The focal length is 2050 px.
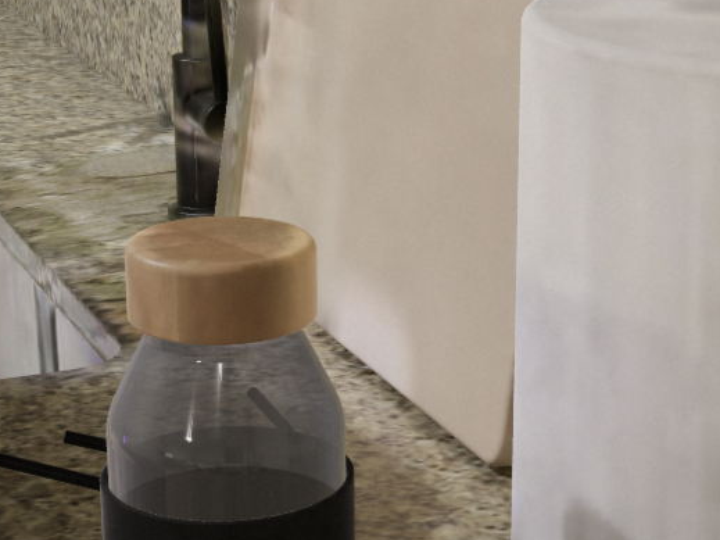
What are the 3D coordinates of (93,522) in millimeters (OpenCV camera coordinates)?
(-120, 114, 924)

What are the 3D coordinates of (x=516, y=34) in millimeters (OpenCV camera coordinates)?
(73, -110, 953)

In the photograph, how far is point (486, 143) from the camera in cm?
97.9

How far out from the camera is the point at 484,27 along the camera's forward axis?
3.226 ft

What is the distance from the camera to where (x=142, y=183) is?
149.5cm

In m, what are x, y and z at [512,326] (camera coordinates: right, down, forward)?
(0.071, 0.026, 0.950)

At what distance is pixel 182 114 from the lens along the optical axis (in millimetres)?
1380

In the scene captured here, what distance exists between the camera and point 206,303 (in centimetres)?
51.8

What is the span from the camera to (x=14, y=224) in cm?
139.4

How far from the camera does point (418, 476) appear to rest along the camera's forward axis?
971mm

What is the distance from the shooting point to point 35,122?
5.517ft

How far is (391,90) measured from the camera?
1082 mm

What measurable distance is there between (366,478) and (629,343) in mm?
452
